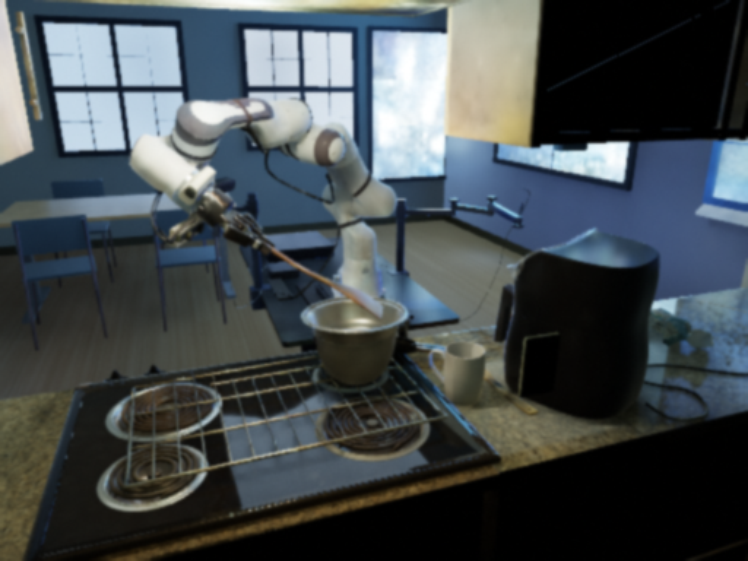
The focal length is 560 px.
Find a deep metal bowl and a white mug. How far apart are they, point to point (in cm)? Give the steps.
Deep metal bowl: pixel (341, 361), depth: about 121.7 cm
White mug: pixel (458, 389), depth: about 124.0 cm
Difference across the image: about 26.5 cm
Depth difference = 124.0 - 121.7 = 2.3 cm
Straight-line distance = sqrt(difference across the image^2 + depth difference^2) = sqrt(26.5^2 + 2.3^2) = 26.6 cm
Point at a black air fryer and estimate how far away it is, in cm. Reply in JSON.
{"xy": [604, 301], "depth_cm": 111.7}
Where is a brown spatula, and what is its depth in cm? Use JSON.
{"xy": [370, 304], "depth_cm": 125.7}
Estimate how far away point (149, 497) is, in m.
0.943
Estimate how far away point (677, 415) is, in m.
1.226
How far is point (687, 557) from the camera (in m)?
1.354
